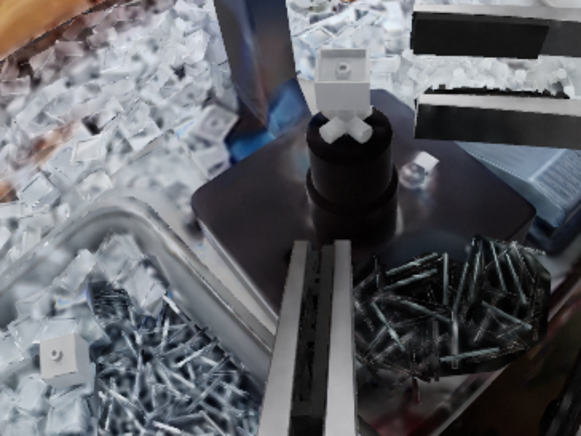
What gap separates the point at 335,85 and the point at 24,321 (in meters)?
0.18

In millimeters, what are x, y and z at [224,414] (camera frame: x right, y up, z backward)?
(-30, -82, -213)

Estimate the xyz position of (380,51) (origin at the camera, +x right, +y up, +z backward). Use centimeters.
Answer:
(5.7, 10.9, -33.0)

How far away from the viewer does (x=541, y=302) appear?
18.5 cm

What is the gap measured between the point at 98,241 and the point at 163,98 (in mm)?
123

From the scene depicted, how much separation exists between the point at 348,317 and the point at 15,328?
0.19 m

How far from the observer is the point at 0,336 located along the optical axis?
22.9cm

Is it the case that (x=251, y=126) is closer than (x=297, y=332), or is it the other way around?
(x=297, y=332)

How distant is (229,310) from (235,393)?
38 mm

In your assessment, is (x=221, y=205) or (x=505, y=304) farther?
(x=221, y=205)

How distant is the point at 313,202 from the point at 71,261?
0.13 m

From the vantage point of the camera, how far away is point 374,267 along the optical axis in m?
0.20

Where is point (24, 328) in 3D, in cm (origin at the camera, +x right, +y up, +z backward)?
(-12.9, -5.2, -23.1)

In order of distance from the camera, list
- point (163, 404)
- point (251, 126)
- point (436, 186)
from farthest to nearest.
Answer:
point (251, 126) → point (436, 186) → point (163, 404)

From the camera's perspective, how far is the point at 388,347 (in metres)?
0.18

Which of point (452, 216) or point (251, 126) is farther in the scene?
point (251, 126)

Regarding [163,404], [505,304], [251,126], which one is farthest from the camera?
[251,126]

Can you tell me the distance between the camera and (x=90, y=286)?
0.25m

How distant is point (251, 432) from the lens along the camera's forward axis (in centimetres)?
21.0

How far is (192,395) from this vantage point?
0.728ft

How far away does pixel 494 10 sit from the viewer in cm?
16.1

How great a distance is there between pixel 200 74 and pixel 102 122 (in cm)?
7.1

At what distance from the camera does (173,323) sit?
242 mm
